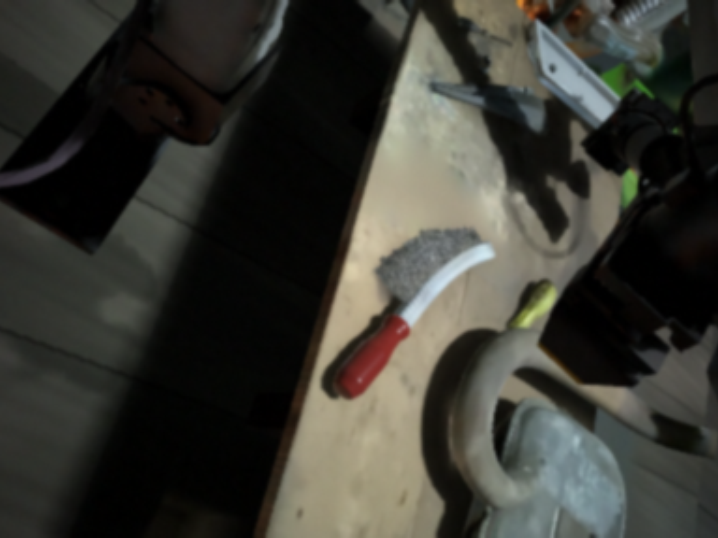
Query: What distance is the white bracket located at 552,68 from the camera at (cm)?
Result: 84.8 cm.
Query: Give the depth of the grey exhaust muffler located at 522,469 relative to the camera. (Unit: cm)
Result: 58.8 cm.
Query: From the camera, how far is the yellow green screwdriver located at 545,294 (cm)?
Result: 73.1 cm.
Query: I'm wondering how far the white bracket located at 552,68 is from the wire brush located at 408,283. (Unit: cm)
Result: 44.8 cm.
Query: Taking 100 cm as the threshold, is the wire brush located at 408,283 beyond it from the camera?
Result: No.
